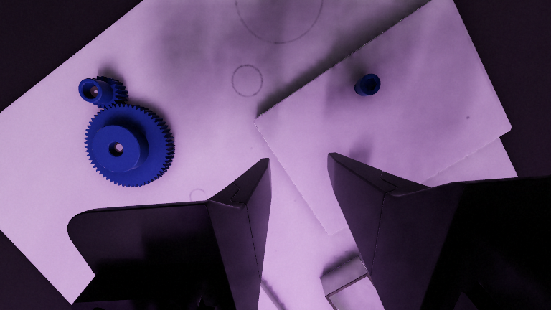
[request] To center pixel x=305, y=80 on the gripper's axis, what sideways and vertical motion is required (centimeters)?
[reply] 1.0 cm to the right, 3.7 cm up
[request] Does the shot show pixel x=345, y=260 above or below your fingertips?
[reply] below
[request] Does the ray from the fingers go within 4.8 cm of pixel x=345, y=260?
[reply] no
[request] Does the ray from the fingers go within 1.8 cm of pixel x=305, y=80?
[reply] no
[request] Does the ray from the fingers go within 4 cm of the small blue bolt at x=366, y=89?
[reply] no
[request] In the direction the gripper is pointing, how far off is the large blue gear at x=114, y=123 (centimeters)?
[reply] 4.6 cm
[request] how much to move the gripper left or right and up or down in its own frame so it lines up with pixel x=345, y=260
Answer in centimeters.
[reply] 4.8 cm to the right, 10.6 cm down
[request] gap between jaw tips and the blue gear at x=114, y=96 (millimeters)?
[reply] 139 mm
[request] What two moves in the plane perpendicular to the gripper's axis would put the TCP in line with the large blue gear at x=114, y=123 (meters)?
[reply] 0.129 m to the left, 0.010 m up
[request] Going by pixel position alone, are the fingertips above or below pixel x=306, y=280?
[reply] above
